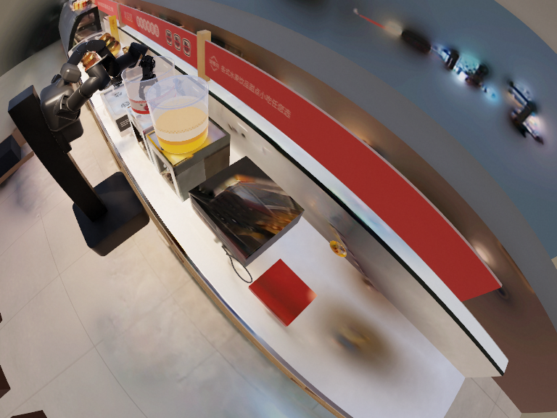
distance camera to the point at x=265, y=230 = 113.8 cm
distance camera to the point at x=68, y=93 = 85.6 cm
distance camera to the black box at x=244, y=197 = 120.7 cm
